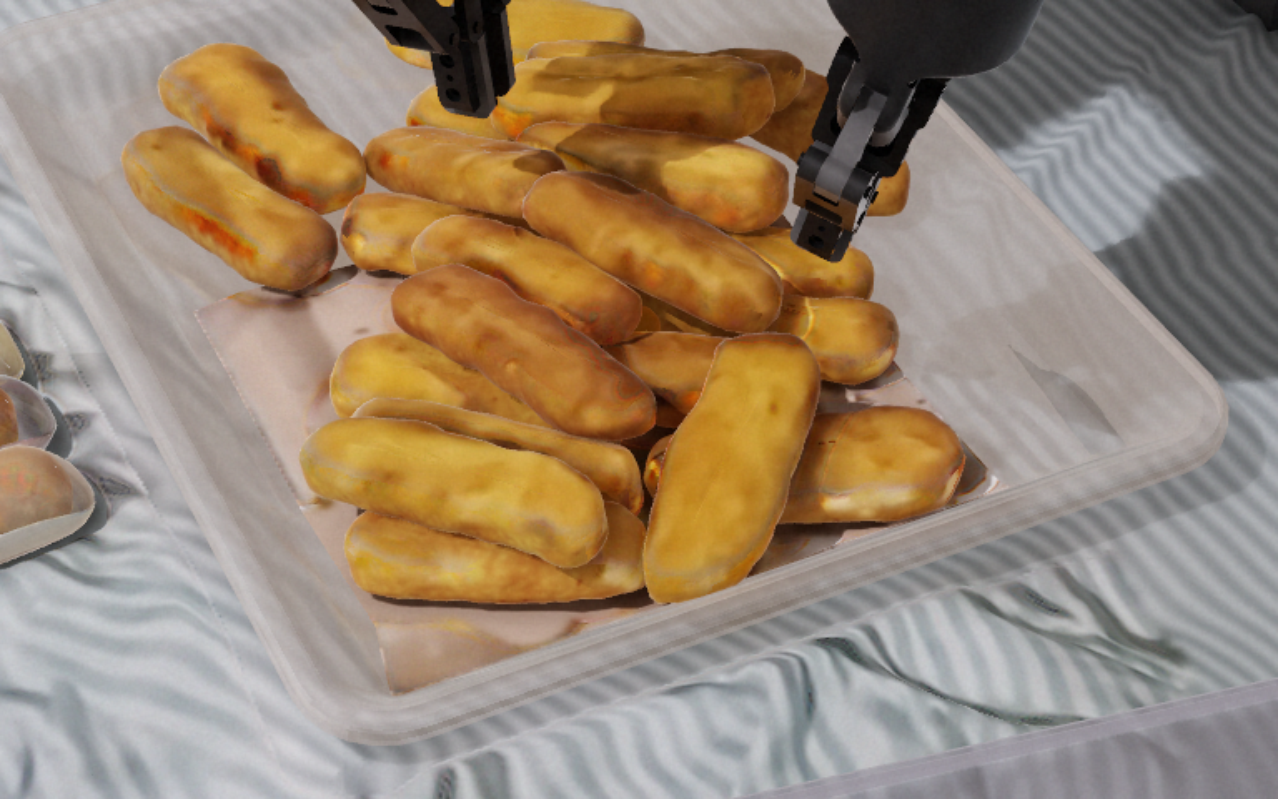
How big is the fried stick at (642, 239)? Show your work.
Physical size ~ 11.0 cm
Endpoints: (532, 184), (780, 308)
Size in the image = sqrt((780 - 532)**2 + (308 - 184)**2) = 277 px
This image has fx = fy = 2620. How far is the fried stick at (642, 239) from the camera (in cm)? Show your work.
Distance from the camera = focal length * physical size / size in the image = 2620 * 11.0 / 277 = 104.0 cm
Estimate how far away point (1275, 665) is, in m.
0.948
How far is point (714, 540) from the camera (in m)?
0.946
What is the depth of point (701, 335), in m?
1.037
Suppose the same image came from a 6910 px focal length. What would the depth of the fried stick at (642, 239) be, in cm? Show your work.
Distance from the camera = focal length * physical size / size in the image = 6910 * 11.0 / 277 = 274.4 cm
